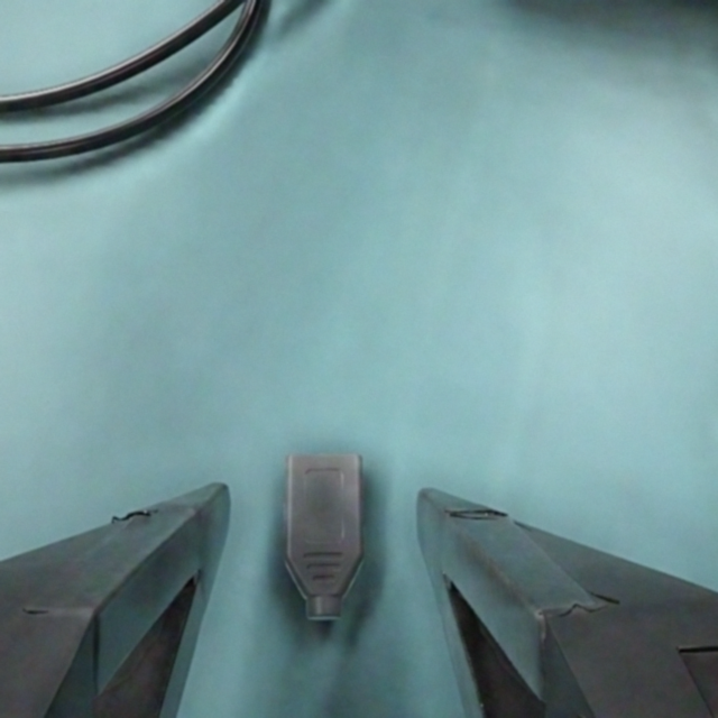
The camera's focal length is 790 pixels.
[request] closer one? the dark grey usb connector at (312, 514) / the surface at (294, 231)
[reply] The dark grey usb connector at (312, 514)
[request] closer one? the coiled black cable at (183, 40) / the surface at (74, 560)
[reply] The surface at (74, 560)
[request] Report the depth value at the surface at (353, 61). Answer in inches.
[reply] Roughly 9.4in
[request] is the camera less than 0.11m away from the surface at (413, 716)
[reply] Nope
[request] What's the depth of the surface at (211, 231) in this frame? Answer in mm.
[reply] Roughly 212mm
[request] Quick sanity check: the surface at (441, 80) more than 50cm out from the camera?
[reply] Nope
